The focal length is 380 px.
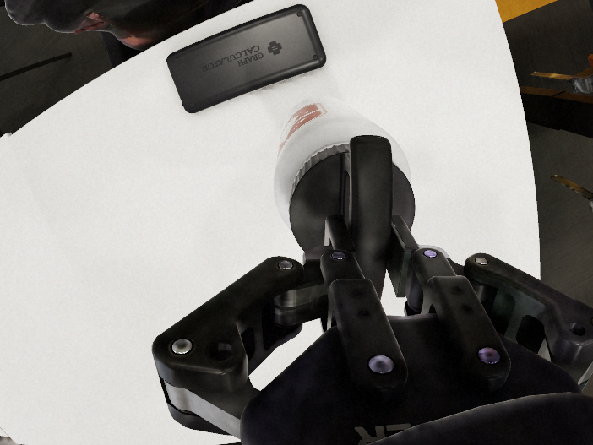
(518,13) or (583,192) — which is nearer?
(583,192)

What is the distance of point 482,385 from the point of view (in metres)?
0.07

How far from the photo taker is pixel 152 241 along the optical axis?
21.37 inches

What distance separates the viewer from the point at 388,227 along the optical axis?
5.87 inches

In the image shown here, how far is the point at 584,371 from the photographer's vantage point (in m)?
0.08

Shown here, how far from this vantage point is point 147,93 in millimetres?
458

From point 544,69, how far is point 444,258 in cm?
138.9

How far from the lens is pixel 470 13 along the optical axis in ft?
1.34

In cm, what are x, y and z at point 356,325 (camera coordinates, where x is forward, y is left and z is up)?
(8.5, -1.4, -2.4)

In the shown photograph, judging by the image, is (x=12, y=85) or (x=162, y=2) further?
(x=12, y=85)

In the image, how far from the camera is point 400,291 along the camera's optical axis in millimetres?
142

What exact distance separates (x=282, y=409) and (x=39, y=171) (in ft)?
1.99

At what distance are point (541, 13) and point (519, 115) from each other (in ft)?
3.18

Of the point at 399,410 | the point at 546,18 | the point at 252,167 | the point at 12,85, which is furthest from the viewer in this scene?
the point at 12,85

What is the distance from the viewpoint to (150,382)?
2.187 ft

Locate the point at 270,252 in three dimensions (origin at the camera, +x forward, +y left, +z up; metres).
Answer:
(0.546, 0.038, -0.043)

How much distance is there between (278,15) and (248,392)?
1.414 feet
